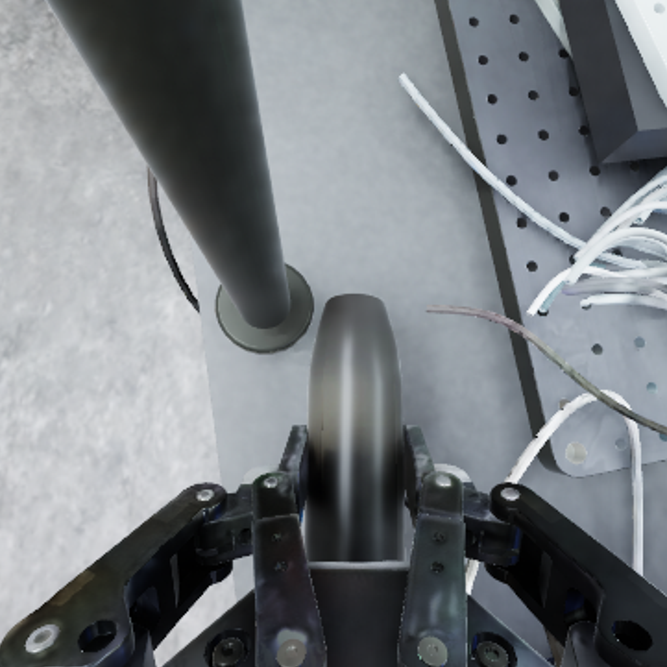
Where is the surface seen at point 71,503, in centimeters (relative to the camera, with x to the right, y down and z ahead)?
(-64.4, 42.3, 103.6)

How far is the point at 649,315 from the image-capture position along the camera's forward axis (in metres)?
0.225

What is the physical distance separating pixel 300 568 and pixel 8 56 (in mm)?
1661

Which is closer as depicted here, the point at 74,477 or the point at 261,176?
the point at 261,176

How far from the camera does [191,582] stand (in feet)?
0.380

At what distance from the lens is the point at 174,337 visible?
3.696 feet

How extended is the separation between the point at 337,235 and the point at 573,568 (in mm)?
193

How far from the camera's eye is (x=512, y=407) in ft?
0.746

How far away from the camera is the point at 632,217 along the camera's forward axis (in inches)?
8.80

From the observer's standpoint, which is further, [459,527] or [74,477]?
[74,477]

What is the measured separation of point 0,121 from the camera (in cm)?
120.5

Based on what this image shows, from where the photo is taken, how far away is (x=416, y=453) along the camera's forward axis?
14.4 cm

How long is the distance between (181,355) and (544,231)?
1.031 metres

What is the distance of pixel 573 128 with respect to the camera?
0.246 m

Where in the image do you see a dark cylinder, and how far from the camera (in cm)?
(348, 518), 14.2 cm

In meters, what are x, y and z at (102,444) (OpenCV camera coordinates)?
(-0.579, 0.284, 1.066)

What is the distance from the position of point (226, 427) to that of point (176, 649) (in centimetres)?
110.3
